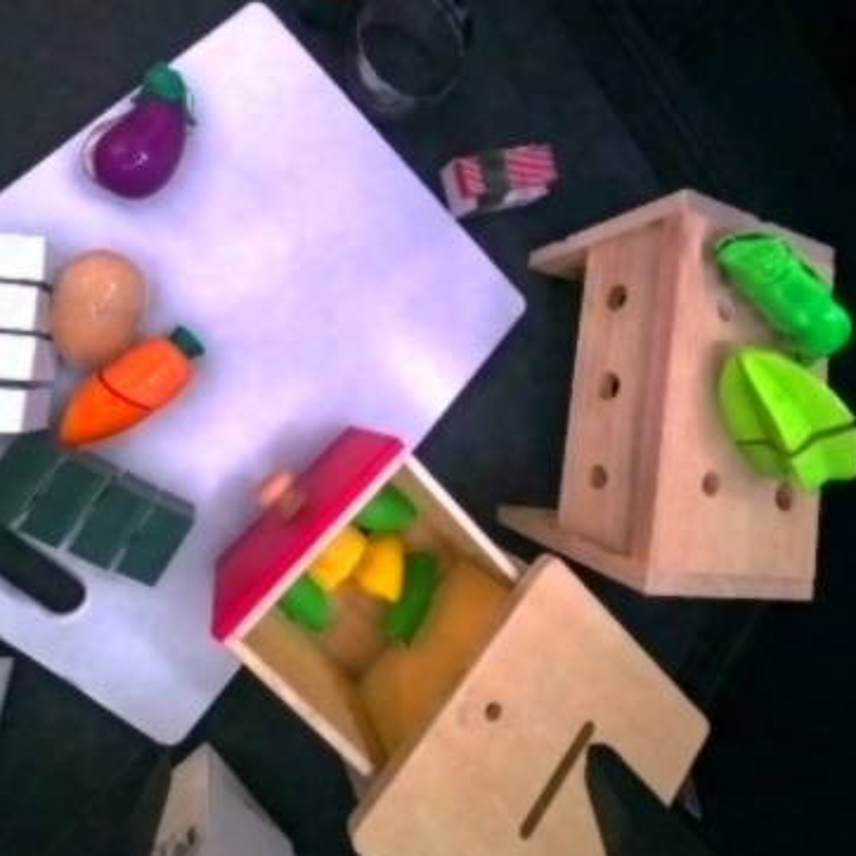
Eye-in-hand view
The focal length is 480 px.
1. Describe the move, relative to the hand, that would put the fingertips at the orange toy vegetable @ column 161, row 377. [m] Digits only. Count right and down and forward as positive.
[-0.110, -0.044, +0.158]
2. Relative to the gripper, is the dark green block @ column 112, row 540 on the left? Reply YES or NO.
YES.
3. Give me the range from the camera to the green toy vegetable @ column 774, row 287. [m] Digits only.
0.236
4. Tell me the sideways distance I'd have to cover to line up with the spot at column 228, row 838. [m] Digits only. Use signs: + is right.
-0.072
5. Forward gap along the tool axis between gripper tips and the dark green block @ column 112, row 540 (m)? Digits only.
0.127
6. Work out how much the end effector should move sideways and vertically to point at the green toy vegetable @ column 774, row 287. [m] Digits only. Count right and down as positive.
[+0.196, -0.090]
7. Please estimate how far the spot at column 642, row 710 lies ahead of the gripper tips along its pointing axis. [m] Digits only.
0.126
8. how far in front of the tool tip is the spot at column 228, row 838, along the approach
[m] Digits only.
0.098
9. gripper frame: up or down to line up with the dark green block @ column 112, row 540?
down
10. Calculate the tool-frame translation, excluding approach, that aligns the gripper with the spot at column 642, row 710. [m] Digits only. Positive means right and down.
[+0.139, +0.128]
